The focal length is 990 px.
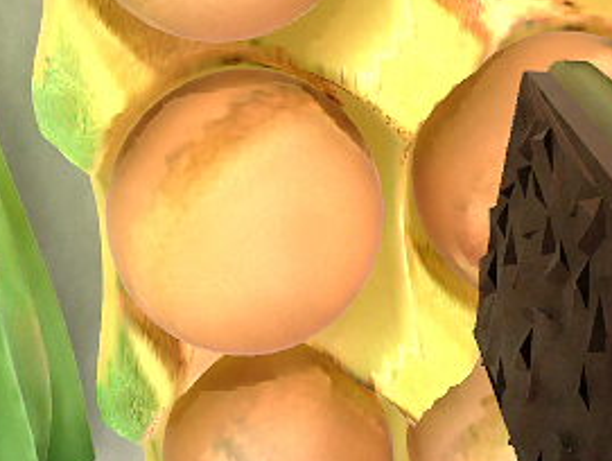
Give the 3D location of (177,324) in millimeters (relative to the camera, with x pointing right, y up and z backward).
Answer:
(-20, -14, -149)

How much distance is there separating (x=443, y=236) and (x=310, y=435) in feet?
0.133

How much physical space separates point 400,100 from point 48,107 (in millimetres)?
49

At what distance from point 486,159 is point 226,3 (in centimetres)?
4.3

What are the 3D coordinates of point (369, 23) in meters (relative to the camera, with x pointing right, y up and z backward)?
(0.009, 0.029, -0.143)

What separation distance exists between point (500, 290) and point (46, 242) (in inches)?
6.18

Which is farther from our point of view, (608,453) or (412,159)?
(412,159)

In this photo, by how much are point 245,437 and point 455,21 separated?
7.4 cm

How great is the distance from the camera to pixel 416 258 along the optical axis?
16.9 cm

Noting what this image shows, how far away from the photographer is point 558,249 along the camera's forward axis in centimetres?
6.9

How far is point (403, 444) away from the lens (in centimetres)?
18.7

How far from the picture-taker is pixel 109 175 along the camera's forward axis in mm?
159

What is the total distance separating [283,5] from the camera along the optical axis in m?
0.135

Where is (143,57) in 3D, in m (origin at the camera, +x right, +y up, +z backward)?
(-0.024, 0.026, -0.149)

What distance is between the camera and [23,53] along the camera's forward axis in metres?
0.204

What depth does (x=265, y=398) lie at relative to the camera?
16.9 centimetres

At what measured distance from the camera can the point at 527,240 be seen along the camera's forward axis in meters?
0.078

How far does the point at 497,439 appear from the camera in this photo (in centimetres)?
16.5

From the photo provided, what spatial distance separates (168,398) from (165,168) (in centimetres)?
4.1
